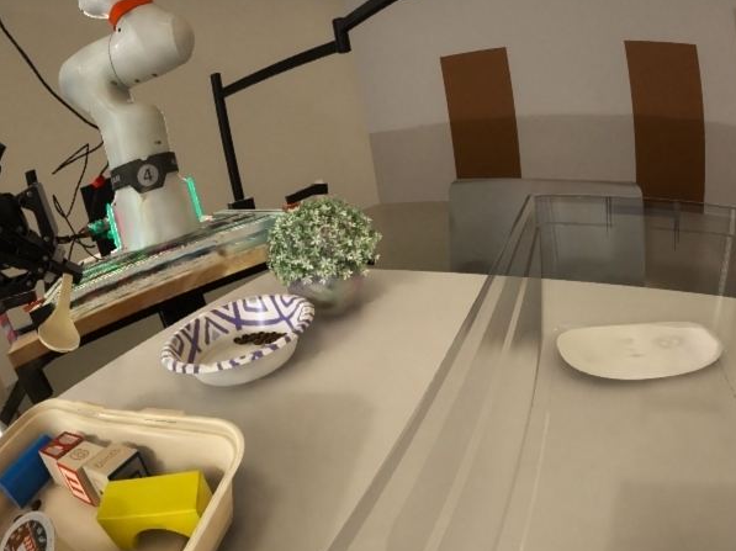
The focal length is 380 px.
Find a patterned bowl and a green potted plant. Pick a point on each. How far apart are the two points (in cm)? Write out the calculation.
Patterned bowl: pixel (212, 348), depth ≈ 37.3 cm
Green potted plant: pixel (313, 252), depth ≈ 34.9 cm
Difference in the image plane ≈ 14.5 cm
Depth difference = 37.3 - 34.9 = 2.4 cm
Distance = √(difference in the image plane² + depth difference²) = √(14.5² + 2.4²) = 14.7 cm
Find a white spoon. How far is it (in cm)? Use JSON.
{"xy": [61, 339], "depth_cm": 23.4}
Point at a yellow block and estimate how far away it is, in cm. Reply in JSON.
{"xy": [126, 510], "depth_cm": 14.8}
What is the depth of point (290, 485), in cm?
20.5
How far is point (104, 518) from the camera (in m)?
0.14
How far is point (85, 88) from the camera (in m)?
0.41
